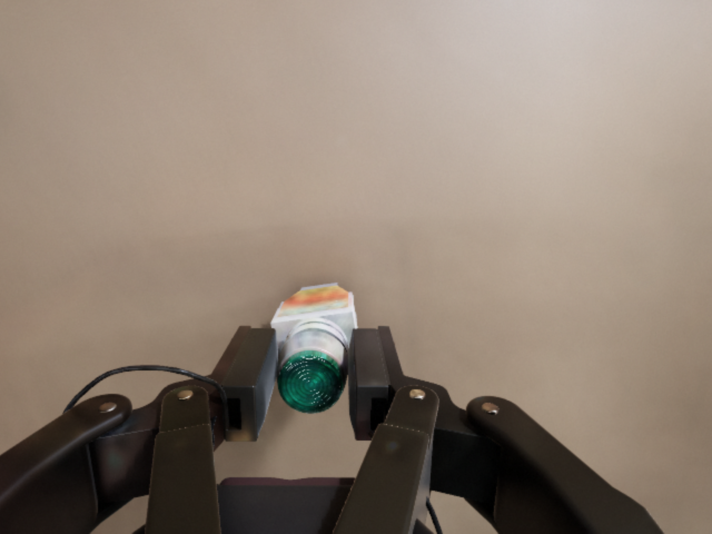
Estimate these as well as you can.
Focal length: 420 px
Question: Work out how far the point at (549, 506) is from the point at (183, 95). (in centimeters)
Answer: About 21.6 cm.

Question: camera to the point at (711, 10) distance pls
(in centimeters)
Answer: About 20.5 cm.

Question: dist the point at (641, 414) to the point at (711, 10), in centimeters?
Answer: About 21.7 cm.

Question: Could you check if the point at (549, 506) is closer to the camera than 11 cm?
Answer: Yes.

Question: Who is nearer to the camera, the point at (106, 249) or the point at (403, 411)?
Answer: The point at (403, 411).

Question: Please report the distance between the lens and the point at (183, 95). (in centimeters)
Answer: About 20.3 cm.

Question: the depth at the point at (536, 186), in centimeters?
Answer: About 22.2 cm.

